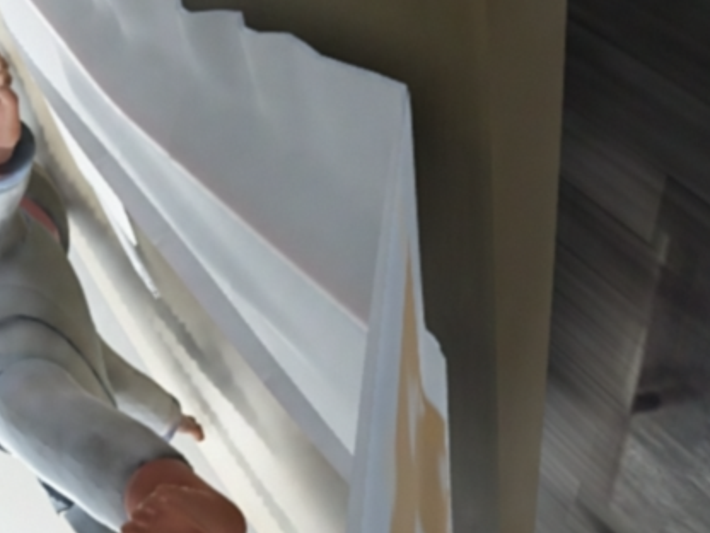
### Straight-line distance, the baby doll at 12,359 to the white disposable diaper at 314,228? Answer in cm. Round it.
43

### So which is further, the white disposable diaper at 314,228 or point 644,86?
point 644,86

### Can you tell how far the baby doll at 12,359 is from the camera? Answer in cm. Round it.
46

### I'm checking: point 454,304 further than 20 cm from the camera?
No

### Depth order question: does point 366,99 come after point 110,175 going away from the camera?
No

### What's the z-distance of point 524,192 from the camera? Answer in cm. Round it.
8

